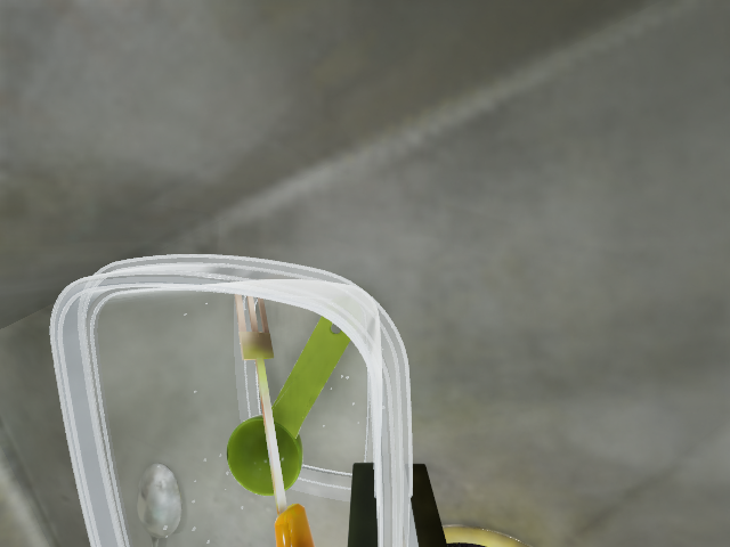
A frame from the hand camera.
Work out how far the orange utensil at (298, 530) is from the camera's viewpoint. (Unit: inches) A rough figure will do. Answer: approx. 4 inches
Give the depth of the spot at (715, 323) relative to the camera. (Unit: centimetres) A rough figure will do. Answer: approx. 10 centimetres
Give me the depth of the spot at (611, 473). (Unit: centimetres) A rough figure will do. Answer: approx. 12 centimetres
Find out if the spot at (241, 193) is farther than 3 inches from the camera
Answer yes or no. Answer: yes
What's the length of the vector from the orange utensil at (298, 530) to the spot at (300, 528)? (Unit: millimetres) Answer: approx. 1 millimetre
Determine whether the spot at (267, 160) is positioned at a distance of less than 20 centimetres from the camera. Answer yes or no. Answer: yes
